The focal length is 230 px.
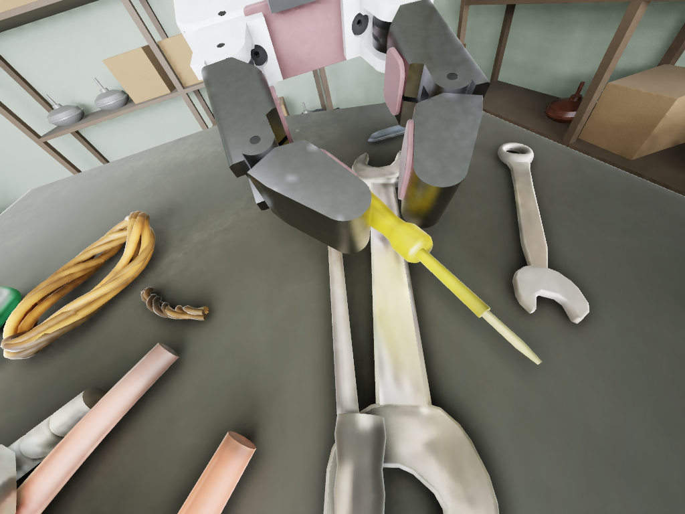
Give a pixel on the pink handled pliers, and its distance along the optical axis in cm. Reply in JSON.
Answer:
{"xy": [65, 456], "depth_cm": 9.5}

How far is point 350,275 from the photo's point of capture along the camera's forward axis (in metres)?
0.138

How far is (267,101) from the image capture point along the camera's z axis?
0.113 metres

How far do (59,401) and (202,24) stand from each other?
0.748 ft

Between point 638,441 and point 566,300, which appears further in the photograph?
point 566,300

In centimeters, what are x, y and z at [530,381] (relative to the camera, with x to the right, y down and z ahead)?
(7.1, 4.7, 8.9)

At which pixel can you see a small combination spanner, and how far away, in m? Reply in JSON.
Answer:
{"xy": [544, 284], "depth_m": 0.105}

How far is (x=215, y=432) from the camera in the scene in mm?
101

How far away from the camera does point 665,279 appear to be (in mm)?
101

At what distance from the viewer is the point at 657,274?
0.338 feet

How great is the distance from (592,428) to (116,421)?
0.189 meters

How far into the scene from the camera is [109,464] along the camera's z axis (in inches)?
3.99

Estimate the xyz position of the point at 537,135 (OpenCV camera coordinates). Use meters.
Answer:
(0.154, -0.096, 0.186)

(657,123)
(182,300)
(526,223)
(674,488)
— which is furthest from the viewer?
(657,123)

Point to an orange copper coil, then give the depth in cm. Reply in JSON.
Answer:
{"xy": [139, 237], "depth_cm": 17.8}

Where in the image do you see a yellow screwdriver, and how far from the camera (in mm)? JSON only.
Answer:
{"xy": [419, 247], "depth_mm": 102}

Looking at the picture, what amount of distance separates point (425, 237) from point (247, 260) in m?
0.121

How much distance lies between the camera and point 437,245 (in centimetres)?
13.8

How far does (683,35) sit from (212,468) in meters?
1.949

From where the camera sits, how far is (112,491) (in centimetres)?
9.5
